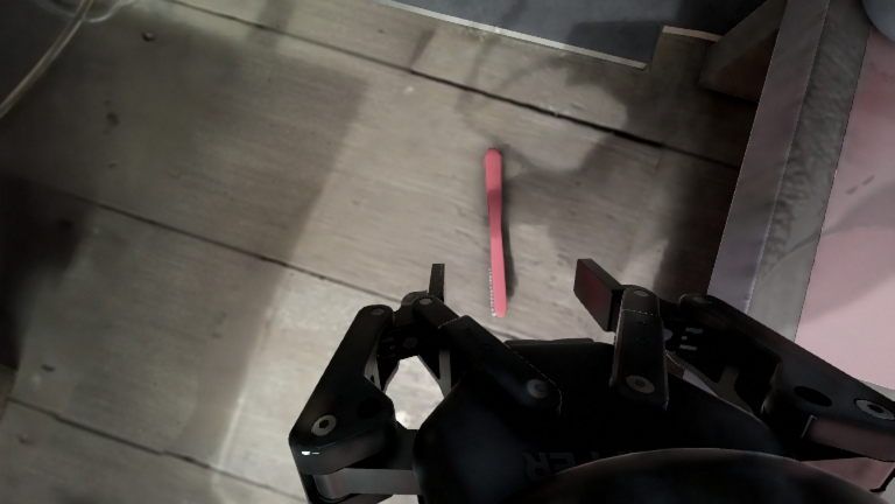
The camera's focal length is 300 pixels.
gripper move toward the point at (54, 450)	Left 361 millimeters; down 171 millimeters; forward 10 millimeters
gripper move toward the point at (91, 184)	Left 333 millimeters; up 34 millimeters; forward 94 millimeters
the point at (666, 254) offset from gripper (L/R)	Right 138 millimeters
tool-frame up/down offset to the red handled brush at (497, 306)	Down 41 millimeters
